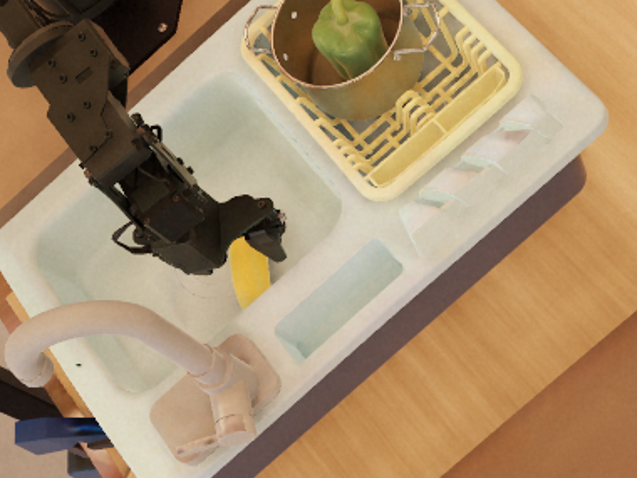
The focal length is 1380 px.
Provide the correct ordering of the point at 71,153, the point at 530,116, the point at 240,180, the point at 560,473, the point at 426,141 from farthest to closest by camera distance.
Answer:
the point at 71,153
the point at 240,180
the point at 426,141
the point at 530,116
the point at 560,473

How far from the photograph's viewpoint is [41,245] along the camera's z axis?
1.013m

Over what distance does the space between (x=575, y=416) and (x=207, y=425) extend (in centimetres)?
23.8

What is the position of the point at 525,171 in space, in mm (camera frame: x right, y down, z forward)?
(132, -43, 882)

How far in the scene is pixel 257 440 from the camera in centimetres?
91.5

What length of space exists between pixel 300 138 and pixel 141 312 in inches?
9.23

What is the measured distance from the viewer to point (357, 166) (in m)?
0.923

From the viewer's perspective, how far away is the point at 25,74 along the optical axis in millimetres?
828

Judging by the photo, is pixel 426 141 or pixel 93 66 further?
pixel 426 141

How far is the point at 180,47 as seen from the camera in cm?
122.3

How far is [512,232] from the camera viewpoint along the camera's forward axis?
36.37 inches

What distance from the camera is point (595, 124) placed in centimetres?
87.6

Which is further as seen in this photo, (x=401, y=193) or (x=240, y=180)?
(x=240, y=180)

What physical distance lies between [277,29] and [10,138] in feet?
1.243

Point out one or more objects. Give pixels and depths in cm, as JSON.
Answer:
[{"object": "yellow dish rack", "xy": [399, 165], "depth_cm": 93.6}, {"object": "faucet spout", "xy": [84, 317], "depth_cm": 74.9}]

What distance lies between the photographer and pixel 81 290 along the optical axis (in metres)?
1.041

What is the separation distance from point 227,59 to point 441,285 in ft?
0.771

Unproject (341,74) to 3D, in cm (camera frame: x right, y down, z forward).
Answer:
(1.6, -11.8, 99.4)
